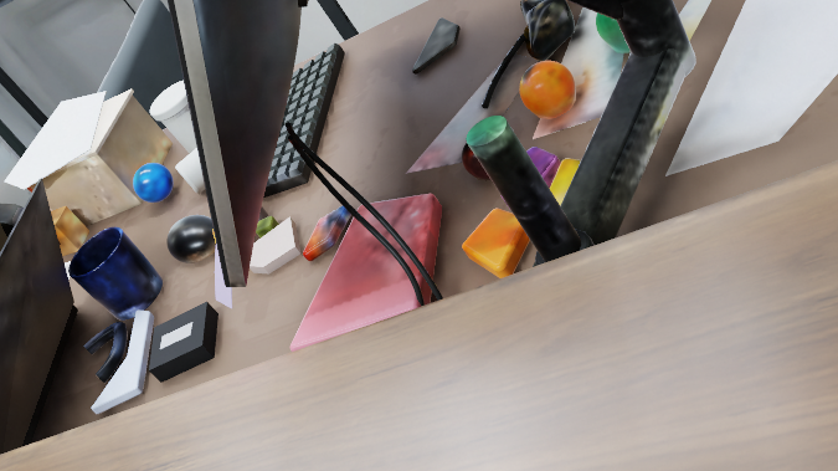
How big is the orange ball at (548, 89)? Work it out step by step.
Physical span ≈ 6.1 cm
Edges: (535, 63), (561, 115)
Span in the image = √((561 - 535)² + (115 - 63)²) = 58 px
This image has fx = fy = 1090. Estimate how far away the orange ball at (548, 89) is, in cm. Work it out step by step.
Distance = focal length · physical span / span in the image = 1090 · 6.1 / 58 = 114.6 cm
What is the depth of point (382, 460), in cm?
75.9
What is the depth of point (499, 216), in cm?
104.7
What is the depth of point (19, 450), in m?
1.041
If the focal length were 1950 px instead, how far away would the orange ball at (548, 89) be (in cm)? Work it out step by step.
Distance = focal length · physical span / span in the image = 1950 · 6.1 / 58 = 205.1 cm
